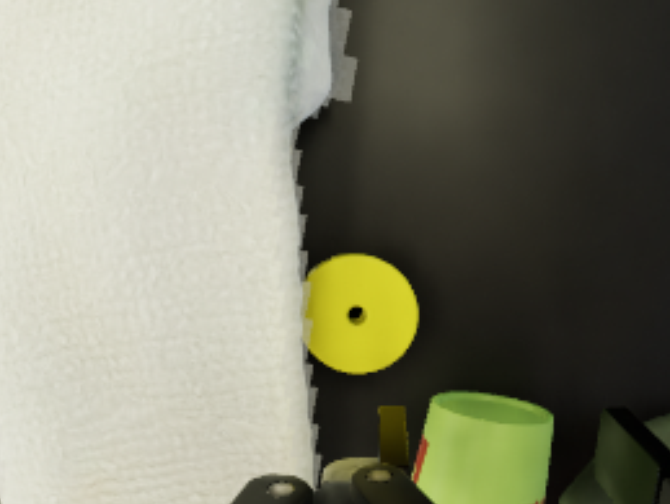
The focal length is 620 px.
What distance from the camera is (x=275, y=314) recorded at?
0.168m

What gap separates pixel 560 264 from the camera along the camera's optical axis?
0.186 meters

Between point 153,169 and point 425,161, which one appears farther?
point 425,161

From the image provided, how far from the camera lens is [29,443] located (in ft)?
0.571

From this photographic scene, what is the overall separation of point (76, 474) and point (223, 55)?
0.428 feet

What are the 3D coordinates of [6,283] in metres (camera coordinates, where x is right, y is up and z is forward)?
(-0.099, -0.006, 0.170)

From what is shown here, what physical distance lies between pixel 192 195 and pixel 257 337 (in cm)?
4.2

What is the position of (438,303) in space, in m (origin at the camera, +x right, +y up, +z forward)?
(0.032, -0.016, 0.190)

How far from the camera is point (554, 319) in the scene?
188 millimetres

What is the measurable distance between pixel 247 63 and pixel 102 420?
0.109 meters

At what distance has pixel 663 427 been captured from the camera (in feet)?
0.592

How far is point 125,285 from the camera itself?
0.165 meters

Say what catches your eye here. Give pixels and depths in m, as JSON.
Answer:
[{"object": "yellow disc", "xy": [384, 298], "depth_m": 0.180}]

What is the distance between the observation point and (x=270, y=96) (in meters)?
0.152

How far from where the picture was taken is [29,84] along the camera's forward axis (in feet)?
0.526

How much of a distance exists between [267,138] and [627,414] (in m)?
0.117
